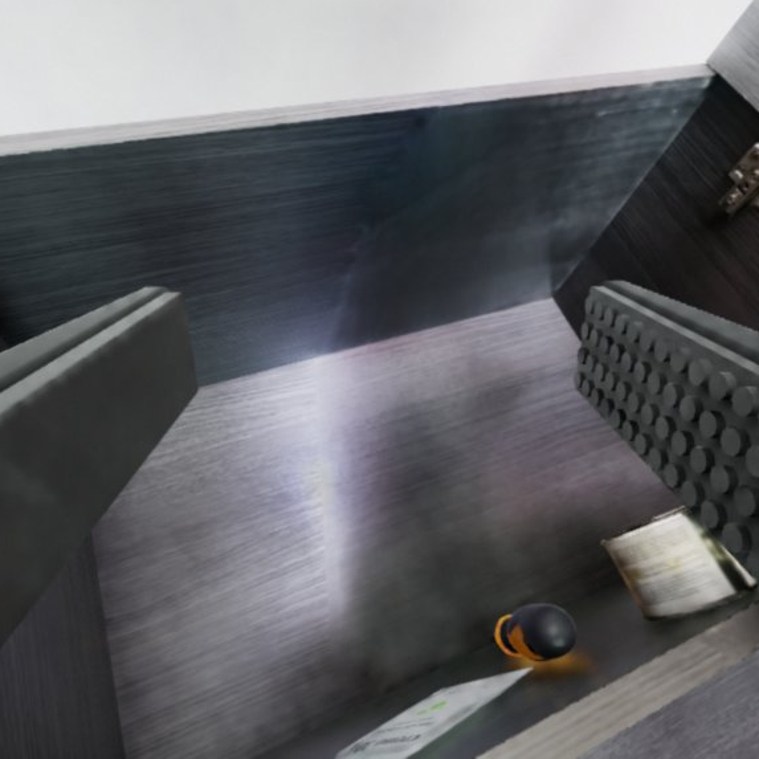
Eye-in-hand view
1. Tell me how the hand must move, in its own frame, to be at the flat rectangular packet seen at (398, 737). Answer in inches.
It's 0.5 in right, 9.0 in down and 2.3 in forward in the gripper's frame.
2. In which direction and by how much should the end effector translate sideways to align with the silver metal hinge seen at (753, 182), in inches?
About 11.5 in right, I think.
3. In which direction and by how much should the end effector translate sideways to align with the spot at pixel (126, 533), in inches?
About 8.6 in left, I think.
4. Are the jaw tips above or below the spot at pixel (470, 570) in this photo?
In the photo, the jaw tips are above the spot at pixel (470, 570).
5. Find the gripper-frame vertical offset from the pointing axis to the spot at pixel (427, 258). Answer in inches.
The up/down offset of the spot at pixel (427, 258) from the tool axis, in the gripper frame, is 1.9 in down.
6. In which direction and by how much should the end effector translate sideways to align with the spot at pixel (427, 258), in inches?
About 2.0 in right, I think.
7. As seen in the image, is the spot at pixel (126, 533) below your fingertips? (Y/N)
Y.
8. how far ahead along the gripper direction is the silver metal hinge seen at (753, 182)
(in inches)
Still 12.4 in.
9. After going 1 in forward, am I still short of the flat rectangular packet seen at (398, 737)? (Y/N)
Y
